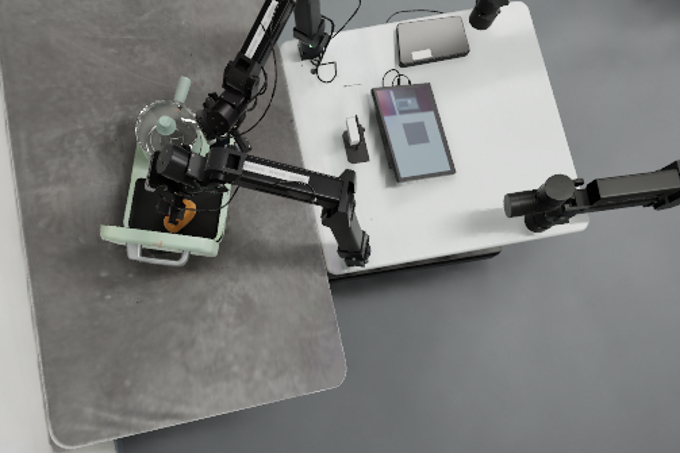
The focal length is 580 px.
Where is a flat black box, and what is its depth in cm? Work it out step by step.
Position in the image: (427, 41)
Endpoints: (397, 46), (466, 34)
Apparent size = √((466 - 397)² + (46 - 34)²) = 70 px
True size ≈ 19.4 cm
Depth = focal length × true size / apparent size = 580 × 19.4 / 70 = 160.7 cm
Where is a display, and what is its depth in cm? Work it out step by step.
Position in the image: (422, 144)
Endpoints: (400, 85), (424, 178)
Apparent size = √((424 - 400)² + (178 - 85)²) = 96 px
True size ≈ 27.2 cm
Depth = focal length × true size / apparent size = 580 × 27.2 / 96 = 164.3 cm
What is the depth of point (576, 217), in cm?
154.2
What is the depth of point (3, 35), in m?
1.64
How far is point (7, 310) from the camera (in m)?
1.36
